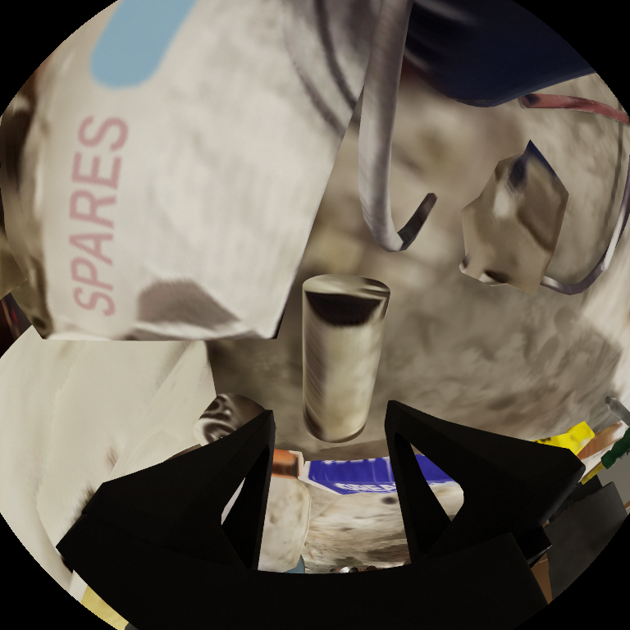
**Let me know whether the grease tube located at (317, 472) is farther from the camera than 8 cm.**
Yes

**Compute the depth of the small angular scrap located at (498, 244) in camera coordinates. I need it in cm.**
7.1 cm

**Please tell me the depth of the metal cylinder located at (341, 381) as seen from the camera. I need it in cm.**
9.0 cm

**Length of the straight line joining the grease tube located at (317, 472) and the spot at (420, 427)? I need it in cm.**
11.2 cm

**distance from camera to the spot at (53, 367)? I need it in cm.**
7.2 cm

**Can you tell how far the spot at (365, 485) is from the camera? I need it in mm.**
134 mm

